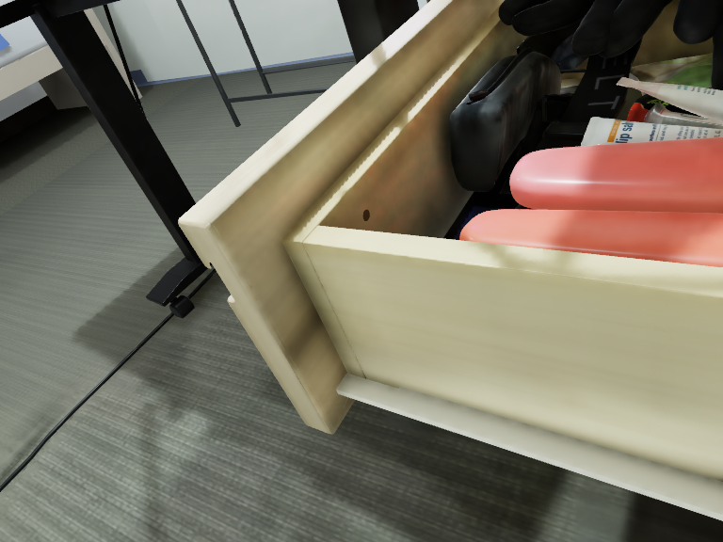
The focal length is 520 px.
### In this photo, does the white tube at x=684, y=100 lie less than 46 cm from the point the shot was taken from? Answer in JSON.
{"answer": true}

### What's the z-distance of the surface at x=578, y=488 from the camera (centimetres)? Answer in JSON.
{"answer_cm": 72.4}

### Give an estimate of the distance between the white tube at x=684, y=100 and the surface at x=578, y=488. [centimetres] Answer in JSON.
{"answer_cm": 60.9}

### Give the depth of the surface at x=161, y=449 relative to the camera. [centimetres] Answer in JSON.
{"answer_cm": 100.7}

